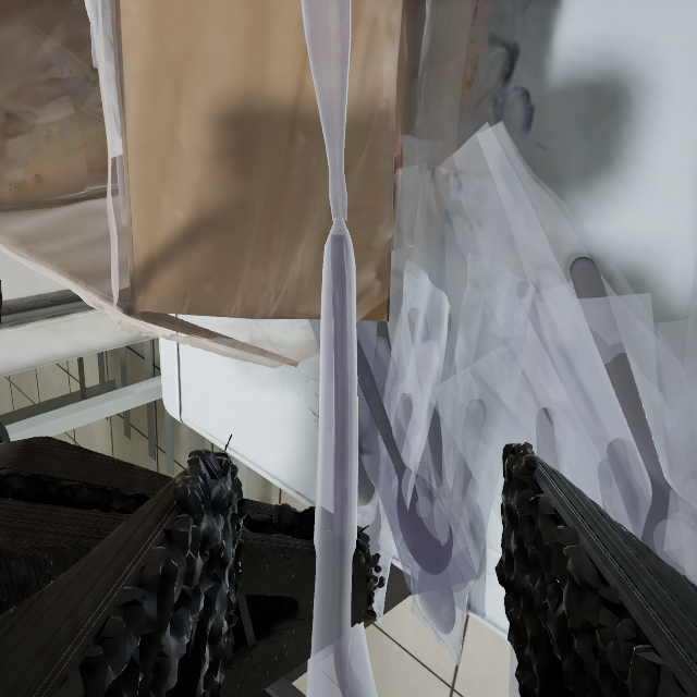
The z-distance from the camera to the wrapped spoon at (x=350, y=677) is 14.7 cm.
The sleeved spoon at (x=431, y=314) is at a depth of 34.2 cm.
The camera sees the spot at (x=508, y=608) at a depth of 9.4 cm.
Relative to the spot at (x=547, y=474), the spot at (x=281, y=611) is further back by 6.2 cm.
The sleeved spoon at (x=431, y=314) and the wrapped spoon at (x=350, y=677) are 21.5 cm apart.
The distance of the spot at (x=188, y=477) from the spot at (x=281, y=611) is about 7.9 cm.
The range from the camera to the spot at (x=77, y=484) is 15.0 cm.
